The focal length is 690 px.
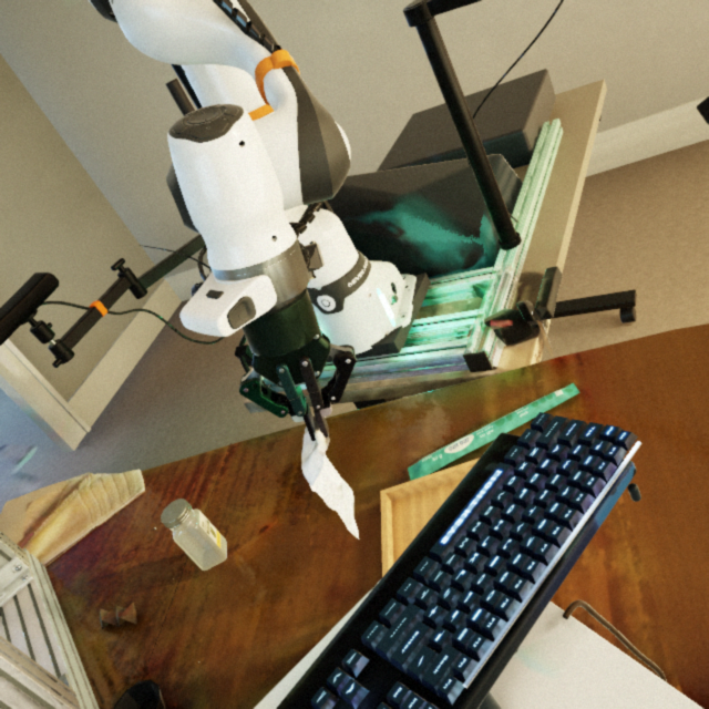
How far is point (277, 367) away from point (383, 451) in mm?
362

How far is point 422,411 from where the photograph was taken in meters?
1.061

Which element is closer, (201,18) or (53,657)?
(201,18)

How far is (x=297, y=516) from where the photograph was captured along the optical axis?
1.007 meters

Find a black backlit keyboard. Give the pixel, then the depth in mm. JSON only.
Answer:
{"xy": [542, 479], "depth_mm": 551}

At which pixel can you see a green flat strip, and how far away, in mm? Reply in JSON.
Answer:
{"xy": [451, 451], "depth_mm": 950}

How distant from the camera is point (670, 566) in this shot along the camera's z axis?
69.4cm

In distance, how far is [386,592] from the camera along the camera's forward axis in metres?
0.548

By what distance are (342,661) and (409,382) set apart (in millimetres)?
707

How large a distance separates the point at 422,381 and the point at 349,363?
1.509ft

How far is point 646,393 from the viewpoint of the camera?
88.2 cm

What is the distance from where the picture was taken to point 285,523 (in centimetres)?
100.8

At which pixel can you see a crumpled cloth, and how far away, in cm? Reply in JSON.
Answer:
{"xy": [324, 472], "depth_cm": 79.8}

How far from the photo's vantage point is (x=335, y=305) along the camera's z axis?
1171 millimetres

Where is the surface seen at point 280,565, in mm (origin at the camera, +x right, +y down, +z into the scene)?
(-101, 288, 946)

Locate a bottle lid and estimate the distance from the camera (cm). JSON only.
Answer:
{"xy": [177, 517], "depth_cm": 95.2}

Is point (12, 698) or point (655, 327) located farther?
point (655, 327)

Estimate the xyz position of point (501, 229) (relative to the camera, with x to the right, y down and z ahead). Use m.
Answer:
(0.269, -0.228, 1.270)

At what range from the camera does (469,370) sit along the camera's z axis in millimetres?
1133

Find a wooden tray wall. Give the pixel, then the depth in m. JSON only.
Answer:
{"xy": [464, 469], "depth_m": 0.895}

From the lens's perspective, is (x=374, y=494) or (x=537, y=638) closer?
(x=537, y=638)

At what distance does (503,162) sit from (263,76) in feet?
2.852
